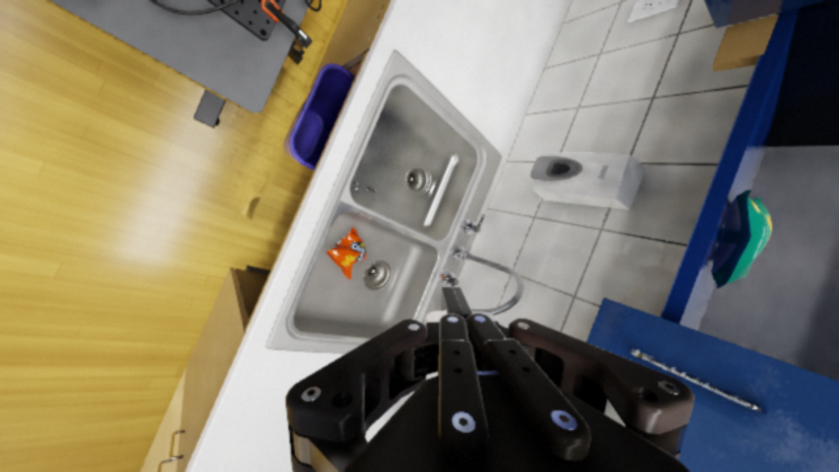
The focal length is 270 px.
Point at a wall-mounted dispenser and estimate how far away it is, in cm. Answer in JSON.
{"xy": [552, 165], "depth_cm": 80.5}
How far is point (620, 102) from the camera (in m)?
0.83
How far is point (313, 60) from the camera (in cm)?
135.4
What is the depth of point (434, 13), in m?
0.75
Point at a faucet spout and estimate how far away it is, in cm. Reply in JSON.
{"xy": [515, 298], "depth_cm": 70.8}
